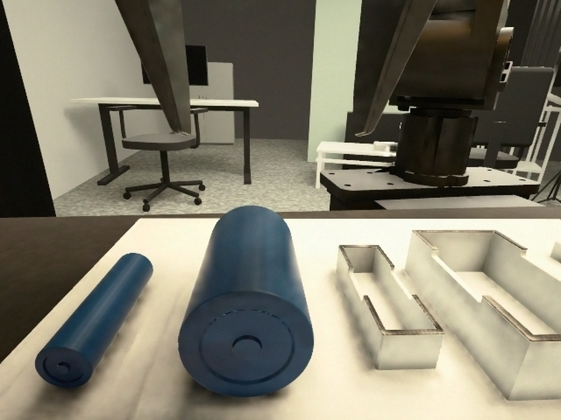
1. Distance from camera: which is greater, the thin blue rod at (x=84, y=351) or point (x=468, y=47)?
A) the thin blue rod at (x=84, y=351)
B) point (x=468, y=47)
B
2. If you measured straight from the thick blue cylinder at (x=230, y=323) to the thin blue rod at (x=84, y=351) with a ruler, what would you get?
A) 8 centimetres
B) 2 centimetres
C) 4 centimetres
C
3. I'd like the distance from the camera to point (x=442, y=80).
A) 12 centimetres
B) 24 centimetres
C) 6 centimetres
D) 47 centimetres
B
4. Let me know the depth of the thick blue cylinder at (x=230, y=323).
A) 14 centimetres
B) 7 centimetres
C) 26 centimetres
B
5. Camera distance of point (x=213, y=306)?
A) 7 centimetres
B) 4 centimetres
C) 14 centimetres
A
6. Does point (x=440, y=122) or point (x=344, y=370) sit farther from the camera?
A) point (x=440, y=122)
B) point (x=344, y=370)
A
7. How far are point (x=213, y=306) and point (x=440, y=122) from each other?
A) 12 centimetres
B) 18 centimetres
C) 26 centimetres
C
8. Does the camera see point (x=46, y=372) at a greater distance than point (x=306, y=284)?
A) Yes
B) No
B
